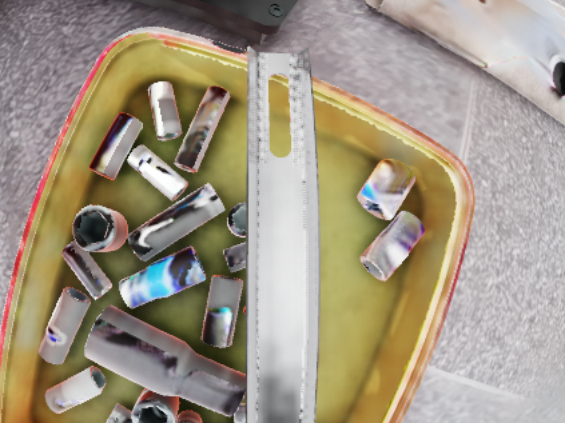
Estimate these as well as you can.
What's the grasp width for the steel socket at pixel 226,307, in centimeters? 1.8 cm
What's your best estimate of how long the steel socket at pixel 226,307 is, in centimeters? 4.1 cm
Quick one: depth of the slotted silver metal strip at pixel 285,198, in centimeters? 9.8 cm
